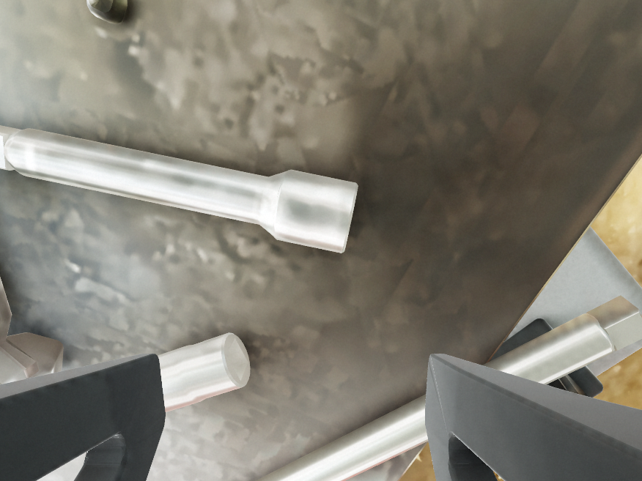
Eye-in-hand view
| viewer distance to the spot at column 283, row 189 | 0.135 m |
| sensor-to-spot at column 112, row 182 distance | 0.142 m |
| further back: the spot at column 445, row 397 or the spot at column 135, row 165 | the spot at column 135, row 165 |
